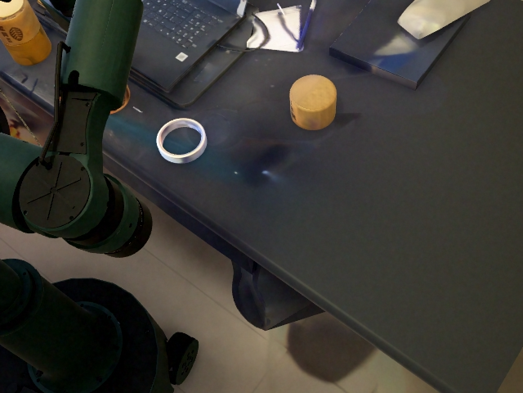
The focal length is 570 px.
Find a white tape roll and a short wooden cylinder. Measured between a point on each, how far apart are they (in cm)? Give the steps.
White tape roll: at (163, 132), depth ≈ 108.7 cm
Short wooden cylinder: at (320, 111), depth ≈ 103.7 cm
Gap in the image plane ≈ 29.8 cm
Depth gap = 108.7 - 103.7 = 5.0 cm
Straight-line distance = sqrt(gap in the image plane^2 + depth gap^2) = sqrt(29.8^2 + 5.0^2) = 30.2 cm
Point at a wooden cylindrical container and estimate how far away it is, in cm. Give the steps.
Location: (33, 56)
Edges: (11, 56), (48, 39)
Span in pixels = sqrt((48 - 11)^2 + (56 - 39)^2) = 41 px
Actual span ≈ 8.4 cm
Depth = focal length * actual span / span in pixels = 570 * 8.4 / 41 = 116.8 cm
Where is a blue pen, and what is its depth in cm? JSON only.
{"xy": [307, 21], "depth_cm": 121.2}
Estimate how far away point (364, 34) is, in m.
1.162
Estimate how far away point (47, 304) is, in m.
1.154
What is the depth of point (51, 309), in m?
1.171
